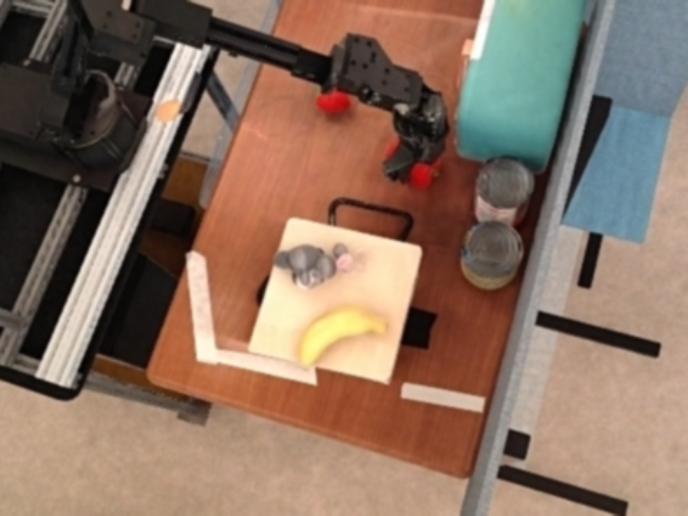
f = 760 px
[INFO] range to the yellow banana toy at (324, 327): 758 millimeters.
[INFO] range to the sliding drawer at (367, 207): 880 millimeters.
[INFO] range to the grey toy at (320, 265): 771 millimeters.
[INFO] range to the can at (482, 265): 837 millimeters.
